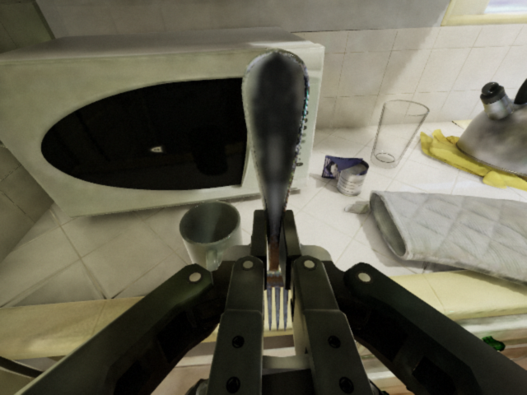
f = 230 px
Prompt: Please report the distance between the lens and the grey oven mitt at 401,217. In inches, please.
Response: About 14.0 inches from the camera.

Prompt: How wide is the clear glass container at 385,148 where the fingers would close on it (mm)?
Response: That'd be about 81 millimetres.

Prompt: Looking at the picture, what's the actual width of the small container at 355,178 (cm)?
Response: roughly 9.4 centimetres

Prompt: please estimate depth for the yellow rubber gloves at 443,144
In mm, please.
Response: 611 millimetres.

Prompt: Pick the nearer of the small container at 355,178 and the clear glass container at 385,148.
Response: That's the small container.

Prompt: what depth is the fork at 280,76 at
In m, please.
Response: Close to 0.075 metres.

